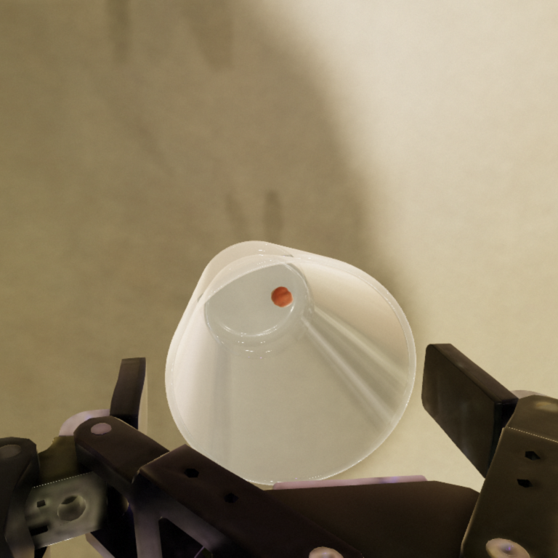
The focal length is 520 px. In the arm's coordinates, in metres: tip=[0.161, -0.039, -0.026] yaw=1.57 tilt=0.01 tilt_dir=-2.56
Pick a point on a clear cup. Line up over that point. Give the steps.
Clear cup: at (259, 363)
Where the gripper would land: (254, 312)
Gap right in the picture ≈ 0.000 m
Gap up in the picture ≈ -0.021 m
Picture right, in the arm's axes = (cos(yaw), sin(yaw)) = (cos(1.57), sin(1.57)) = (0.001, 1.000)
Picture up, in the arm's axes = (-sin(yaw), cos(yaw)) = (-1.000, 0.001)
Move = gap right · picture right + gap up · picture up = 0.000 · (0.001, 1.000) + (-0.021) · (-1.000, 0.001) = (0.021, 0.000) m
New position = tip + move = (0.161, -0.039) + (0.021, 0.000) = (0.182, -0.039) m
Distance to move = √(0.021² + 0.000²) = 0.021 m
Lined up already (within 0.02 m)? 0.021 ≥ 0.02, so no
